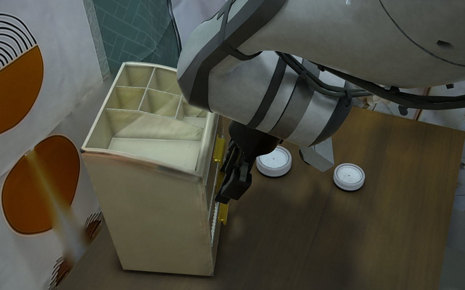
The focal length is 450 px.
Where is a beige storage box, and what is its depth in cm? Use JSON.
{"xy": [165, 170], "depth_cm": 57.4}
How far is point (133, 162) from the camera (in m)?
0.570
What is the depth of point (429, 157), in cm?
93.8
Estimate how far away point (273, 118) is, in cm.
44.9
